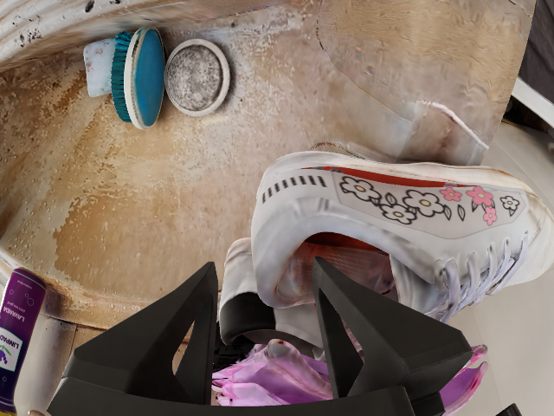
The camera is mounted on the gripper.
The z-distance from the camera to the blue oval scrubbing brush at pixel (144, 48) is 22.8 cm.
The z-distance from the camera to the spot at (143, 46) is 22.5 cm.
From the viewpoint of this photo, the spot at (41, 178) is 26.2 cm away.
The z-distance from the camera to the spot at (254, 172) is 27.6 cm.
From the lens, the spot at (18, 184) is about 23.3 cm away.
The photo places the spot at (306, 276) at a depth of 13.8 cm.
